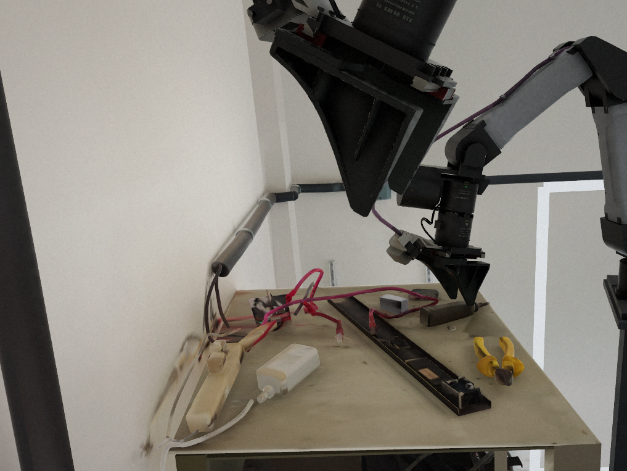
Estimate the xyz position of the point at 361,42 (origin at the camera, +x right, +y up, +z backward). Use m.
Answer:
(0.030, 0.121, -0.343)

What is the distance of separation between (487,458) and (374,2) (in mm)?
591

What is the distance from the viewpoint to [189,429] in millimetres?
628

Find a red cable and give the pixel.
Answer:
[373, 329]

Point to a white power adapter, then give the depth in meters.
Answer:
[288,361], 0.735 meters

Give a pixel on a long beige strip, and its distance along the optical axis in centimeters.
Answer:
[224, 358], 73.7 centimeters

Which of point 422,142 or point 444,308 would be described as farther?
point 444,308

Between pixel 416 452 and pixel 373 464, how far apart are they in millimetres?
261

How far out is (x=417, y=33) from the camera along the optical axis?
0.344m

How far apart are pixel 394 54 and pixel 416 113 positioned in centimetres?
4.7

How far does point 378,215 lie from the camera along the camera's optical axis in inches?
34.71

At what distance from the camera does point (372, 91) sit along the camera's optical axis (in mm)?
317

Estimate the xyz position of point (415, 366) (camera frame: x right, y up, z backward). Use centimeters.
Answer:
(14.2, -18.1, -75.9)

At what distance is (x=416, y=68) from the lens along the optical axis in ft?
1.097

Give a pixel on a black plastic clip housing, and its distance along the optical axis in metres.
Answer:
(457, 389), 0.677 metres

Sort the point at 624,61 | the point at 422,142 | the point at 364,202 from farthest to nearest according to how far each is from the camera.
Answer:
the point at 624,61
the point at 422,142
the point at 364,202

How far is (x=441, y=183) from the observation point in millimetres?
885

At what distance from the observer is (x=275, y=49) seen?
33.4cm

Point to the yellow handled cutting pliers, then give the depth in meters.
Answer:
(515,366), 0.725 meters

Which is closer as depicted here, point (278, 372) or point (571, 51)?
point (278, 372)

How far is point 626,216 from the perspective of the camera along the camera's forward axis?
0.888m

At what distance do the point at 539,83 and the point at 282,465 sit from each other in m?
0.782
